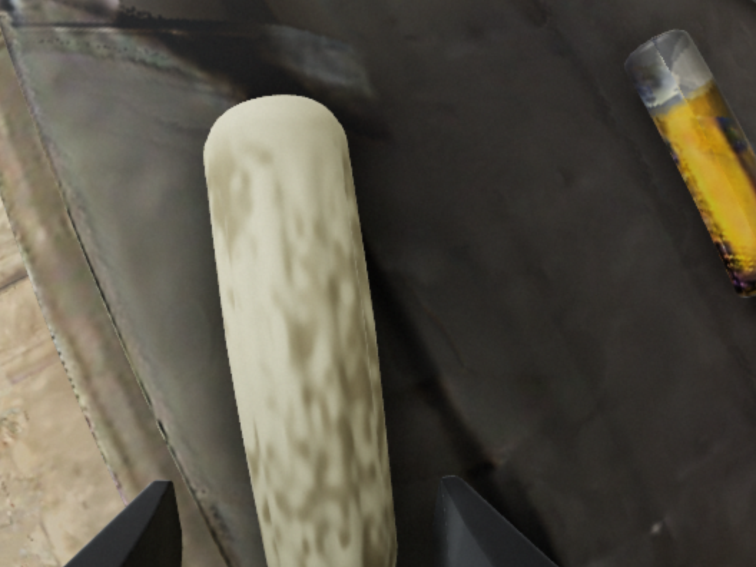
Should the gripper go up or down in the onboard camera view so it's aimed squarely at the surface at <745, 186>?
up
After going 5 centimeters forward, am I still short of the surface at <745, 186>?
nope
Is the surface at <745, 186> leftwards compared to the claw?
nope
